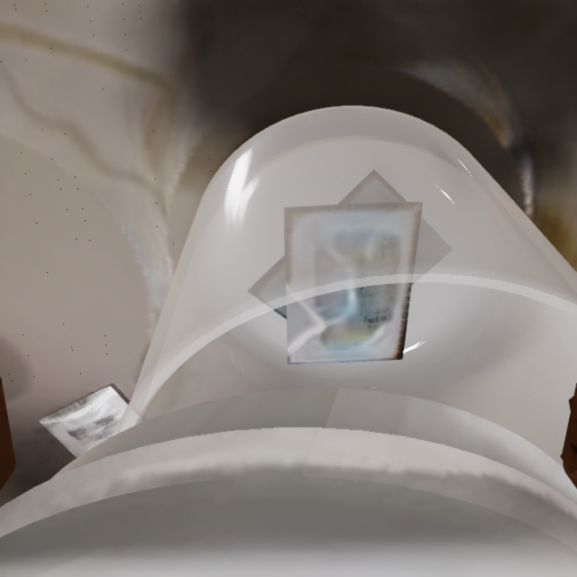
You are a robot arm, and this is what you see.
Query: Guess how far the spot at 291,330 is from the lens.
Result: I'd say 18.1 centimetres.
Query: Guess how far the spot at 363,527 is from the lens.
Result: I'd say 5.7 centimetres.
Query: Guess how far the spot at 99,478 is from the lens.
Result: I'd say 5.7 centimetres.
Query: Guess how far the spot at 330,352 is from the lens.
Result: I'd say 18.5 centimetres.
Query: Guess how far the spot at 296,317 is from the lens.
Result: I'd say 17.8 centimetres.
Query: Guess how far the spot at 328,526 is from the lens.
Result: I'd say 5.6 centimetres.
